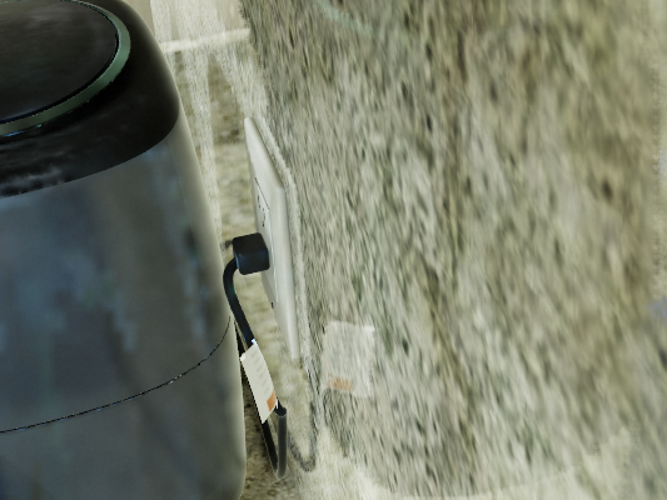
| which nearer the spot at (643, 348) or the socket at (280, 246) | The spot at (643, 348) |
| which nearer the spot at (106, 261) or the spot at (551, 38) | The spot at (551, 38) |
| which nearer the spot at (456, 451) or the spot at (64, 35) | The spot at (456, 451) |
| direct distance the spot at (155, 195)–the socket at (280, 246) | 0.073 meters |
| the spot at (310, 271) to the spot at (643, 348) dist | 0.409 meters |
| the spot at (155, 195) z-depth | 0.746 meters |
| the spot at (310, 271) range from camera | 0.707 meters |
